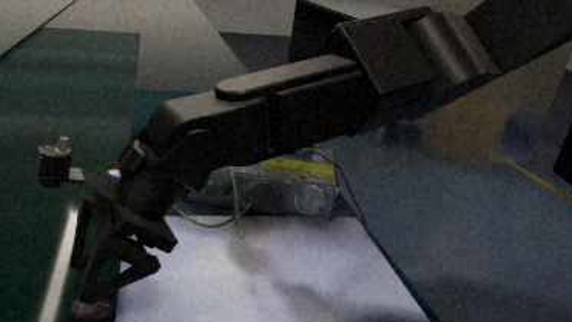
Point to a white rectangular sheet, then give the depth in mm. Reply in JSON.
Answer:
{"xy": [256, 290], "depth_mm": 536}

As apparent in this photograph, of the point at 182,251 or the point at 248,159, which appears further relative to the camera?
the point at 182,251

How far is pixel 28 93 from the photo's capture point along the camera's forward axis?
3.563 feet

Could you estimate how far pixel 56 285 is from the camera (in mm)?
493

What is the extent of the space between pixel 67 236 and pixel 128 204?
0.22 metres

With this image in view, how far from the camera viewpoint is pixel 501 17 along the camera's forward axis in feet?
1.95

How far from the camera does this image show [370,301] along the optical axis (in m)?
0.55

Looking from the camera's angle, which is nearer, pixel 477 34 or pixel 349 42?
pixel 349 42

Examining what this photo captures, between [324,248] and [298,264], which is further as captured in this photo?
[324,248]

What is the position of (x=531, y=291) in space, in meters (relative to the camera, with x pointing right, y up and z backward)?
(0.921, -0.504, -1.963)

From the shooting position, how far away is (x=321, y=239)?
26.00 inches

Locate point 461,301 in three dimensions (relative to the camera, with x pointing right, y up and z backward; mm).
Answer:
(627, -513, -1832)

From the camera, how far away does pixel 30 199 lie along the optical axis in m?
0.65

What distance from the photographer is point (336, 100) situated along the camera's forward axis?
0.50m

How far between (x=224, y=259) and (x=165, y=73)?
3.151 ft

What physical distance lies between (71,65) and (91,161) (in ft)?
2.35

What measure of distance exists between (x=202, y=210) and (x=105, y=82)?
73.0 cm

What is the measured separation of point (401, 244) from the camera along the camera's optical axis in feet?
7.04
